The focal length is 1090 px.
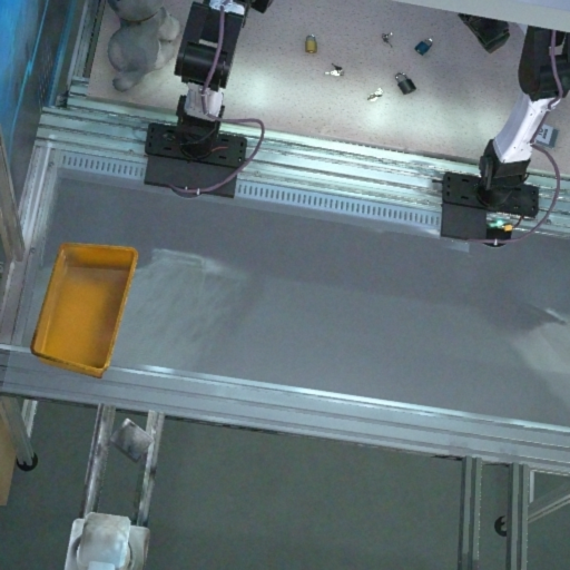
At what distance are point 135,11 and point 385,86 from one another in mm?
559

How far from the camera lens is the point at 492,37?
2174 mm

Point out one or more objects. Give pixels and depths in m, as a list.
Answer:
- orange bin (71, 304): 2.035 m

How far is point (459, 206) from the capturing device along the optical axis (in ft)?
7.28

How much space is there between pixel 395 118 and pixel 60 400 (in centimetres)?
90.9

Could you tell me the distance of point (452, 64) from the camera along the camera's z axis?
236.9 centimetres

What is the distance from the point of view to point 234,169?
2177 mm

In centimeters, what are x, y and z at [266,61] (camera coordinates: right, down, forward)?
(-3.9, -47.2, 230.4)

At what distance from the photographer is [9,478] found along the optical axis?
2607 millimetres

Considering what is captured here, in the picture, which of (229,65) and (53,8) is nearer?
(229,65)

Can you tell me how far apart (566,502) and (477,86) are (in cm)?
93.4

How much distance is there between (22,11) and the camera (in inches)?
71.81

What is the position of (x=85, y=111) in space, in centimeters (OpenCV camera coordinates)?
(-40.7, -35.3, 222.0)

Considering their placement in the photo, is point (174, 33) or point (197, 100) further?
point (174, 33)

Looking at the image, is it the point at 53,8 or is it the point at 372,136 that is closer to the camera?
the point at 53,8

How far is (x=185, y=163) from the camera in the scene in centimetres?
216.8

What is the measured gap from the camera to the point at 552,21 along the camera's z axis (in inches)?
49.94

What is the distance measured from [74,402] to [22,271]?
27.5cm
